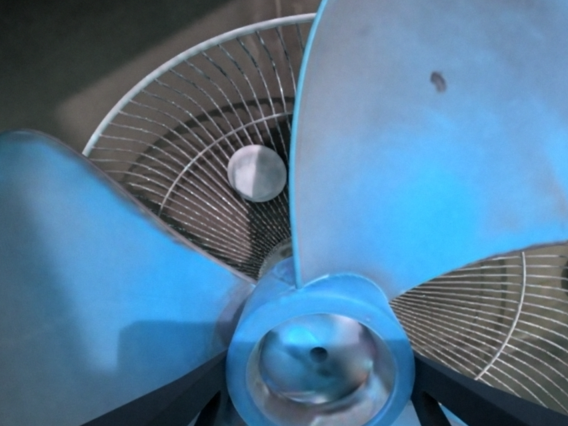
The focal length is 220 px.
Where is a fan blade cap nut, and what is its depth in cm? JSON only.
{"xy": [263, 169], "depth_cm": 16.1}
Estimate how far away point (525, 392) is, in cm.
23.5
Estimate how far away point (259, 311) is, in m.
0.08
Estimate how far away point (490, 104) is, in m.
0.09
